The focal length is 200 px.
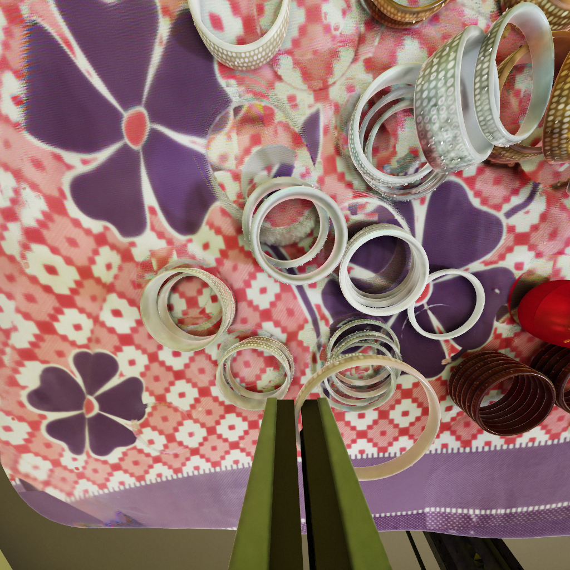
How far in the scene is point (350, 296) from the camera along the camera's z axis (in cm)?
15.0

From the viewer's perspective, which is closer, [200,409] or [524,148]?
[524,148]

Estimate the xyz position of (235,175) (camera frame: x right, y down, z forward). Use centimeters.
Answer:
(-3.9, -8.6, 15.3)

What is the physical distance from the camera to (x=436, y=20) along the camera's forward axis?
0.131 m

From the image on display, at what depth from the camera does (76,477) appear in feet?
0.726

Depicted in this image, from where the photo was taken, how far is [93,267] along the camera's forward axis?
169 millimetres

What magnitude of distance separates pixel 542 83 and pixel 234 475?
0.414 m

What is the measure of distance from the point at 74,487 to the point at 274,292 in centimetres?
32.8

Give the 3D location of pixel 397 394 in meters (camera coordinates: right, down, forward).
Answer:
(0.112, 0.109, 0.194)

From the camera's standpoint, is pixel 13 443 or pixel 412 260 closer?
pixel 412 260

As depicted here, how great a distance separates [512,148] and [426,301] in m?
0.119

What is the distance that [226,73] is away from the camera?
0.138 m

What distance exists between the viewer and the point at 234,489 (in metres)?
0.223

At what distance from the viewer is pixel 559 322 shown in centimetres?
14.4

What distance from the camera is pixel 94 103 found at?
0.143 m

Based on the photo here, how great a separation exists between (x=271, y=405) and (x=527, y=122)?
0.753 ft

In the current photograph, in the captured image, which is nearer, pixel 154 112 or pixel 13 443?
pixel 154 112
